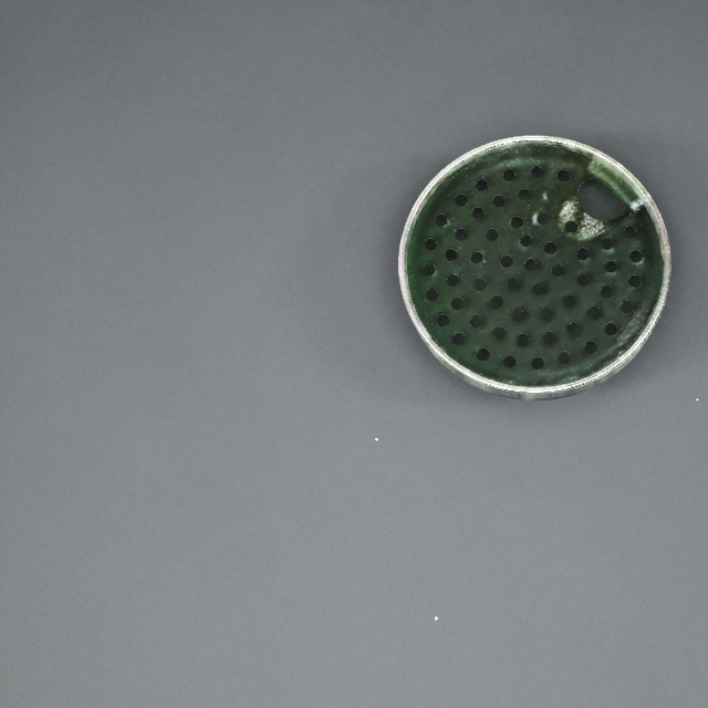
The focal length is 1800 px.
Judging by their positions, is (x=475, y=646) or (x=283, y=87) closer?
(x=475, y=646)

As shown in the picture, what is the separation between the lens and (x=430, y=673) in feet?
1.981

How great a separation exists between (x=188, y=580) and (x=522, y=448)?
0.123 meters

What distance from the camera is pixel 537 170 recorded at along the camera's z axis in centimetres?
62.2

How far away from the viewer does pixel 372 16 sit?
666mm

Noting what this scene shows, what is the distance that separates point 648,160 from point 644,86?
2.8 centimetres

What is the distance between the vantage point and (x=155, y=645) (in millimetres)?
615

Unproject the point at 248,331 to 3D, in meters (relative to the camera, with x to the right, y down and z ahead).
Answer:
(-0.037, -0.008, 0.640)

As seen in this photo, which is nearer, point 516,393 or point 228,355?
point 516,393

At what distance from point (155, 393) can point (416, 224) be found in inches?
4.41

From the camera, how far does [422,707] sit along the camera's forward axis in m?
0.601

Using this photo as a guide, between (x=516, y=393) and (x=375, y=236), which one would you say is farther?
(x=375, y=236)

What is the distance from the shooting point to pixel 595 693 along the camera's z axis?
0.597m

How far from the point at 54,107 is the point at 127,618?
19.2 centimetres

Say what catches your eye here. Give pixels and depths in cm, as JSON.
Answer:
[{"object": "round drip tray", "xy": [556, 391], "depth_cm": 58.6}]

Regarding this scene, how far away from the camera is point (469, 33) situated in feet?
2.168

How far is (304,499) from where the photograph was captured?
2.043 ft

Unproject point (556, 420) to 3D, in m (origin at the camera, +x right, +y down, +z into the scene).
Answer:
(0.070, 0.023, 0.621)
